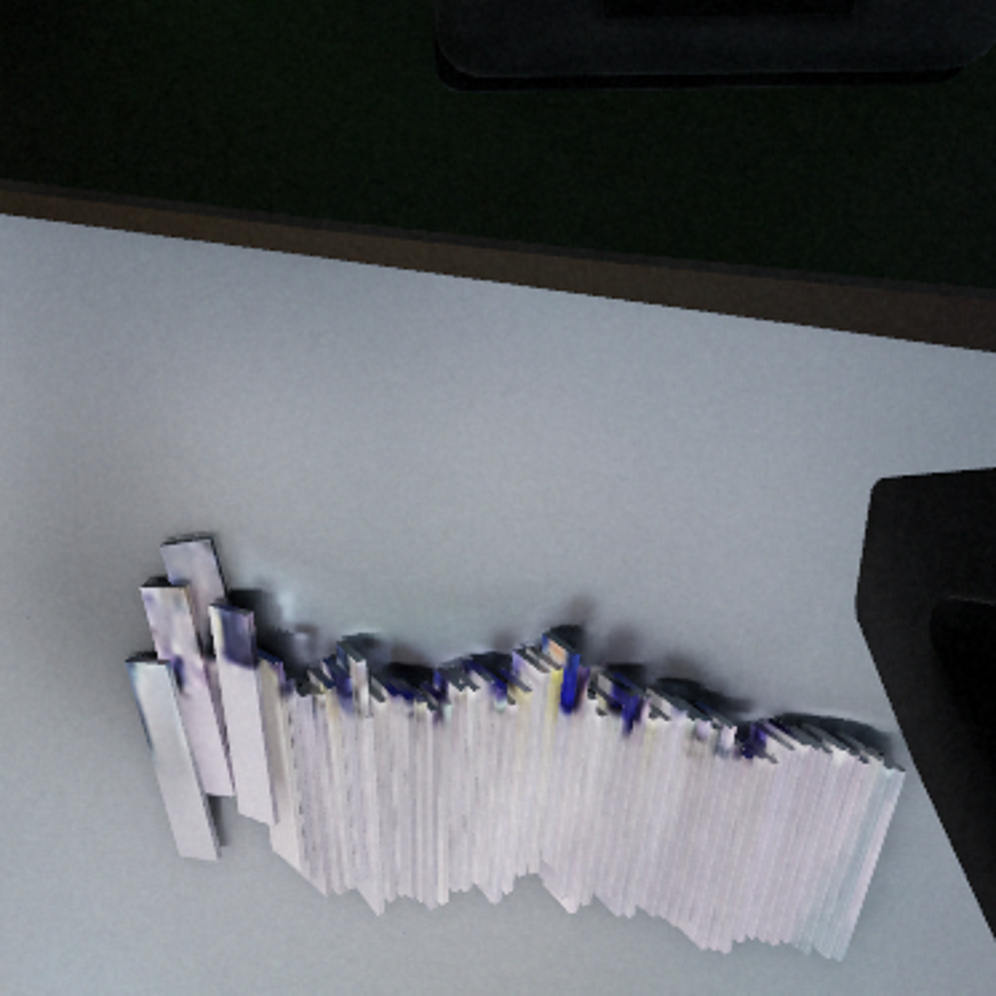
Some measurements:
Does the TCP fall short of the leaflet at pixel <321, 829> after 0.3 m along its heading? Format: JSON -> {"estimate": false}
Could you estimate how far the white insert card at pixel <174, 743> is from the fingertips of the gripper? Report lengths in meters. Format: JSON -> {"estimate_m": 0.269}
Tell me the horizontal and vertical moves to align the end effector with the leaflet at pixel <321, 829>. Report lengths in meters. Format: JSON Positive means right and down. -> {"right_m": -0.050, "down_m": 0.188}
